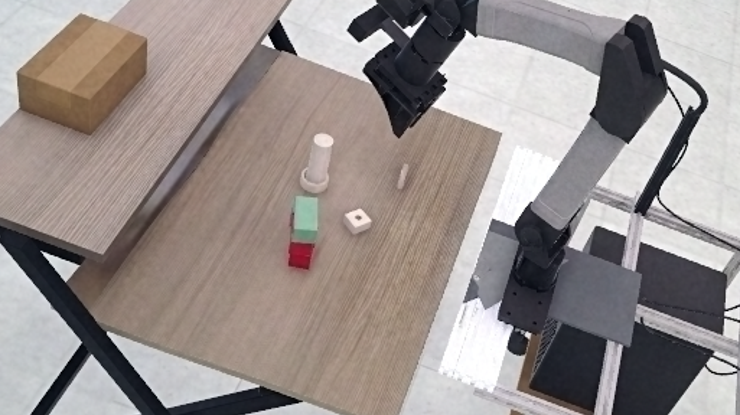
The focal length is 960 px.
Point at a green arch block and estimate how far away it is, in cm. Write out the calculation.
Location: (305, 218)
Opposite edges: (304, 196), (304, 243)
Apparent span = 243 − 196 = 47 px
Physical span ≈ 6.7 cm
Depth = focal length × physical span / apparent span = 960 × 6.7 / 47 = 136.9 cm
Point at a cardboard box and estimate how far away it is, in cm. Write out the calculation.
Location: (72, 85)
Opposite edges: (41, 117), (122, 27)
Apparent span = √((122 − 41)² + (117 − 27)²) = 121 px
Physical span ≈ 16.3 cm
Depth = focal length × physical span / apparent span = 960 × 16.3 / 121 = 129.3 cm
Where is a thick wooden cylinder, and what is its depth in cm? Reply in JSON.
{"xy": [325, 147], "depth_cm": 140.3}
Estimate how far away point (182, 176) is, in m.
1.41
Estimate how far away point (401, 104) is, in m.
1.35
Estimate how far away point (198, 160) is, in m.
1.45
